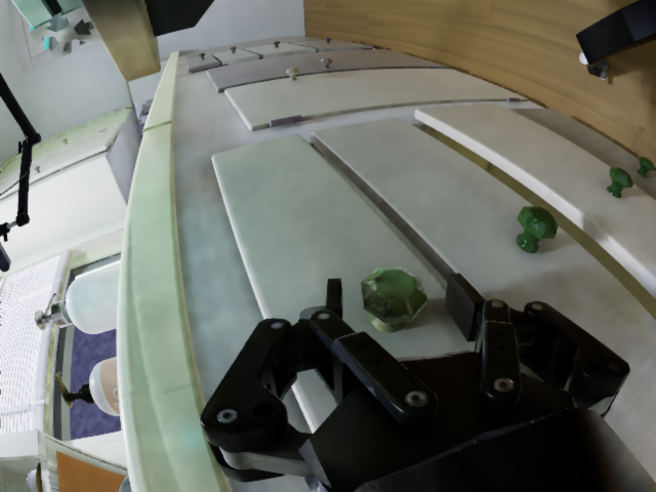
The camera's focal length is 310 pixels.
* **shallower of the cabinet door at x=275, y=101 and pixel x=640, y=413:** Pixel x=640, y=413
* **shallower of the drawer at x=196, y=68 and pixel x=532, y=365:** Pixel x=532, y=365
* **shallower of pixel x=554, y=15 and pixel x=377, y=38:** Pixel x=554, y=15
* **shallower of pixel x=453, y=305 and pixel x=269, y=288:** Pixel x=453, y=305
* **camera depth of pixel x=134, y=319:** 17.1 cm
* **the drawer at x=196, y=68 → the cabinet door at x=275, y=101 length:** 64.2 cm
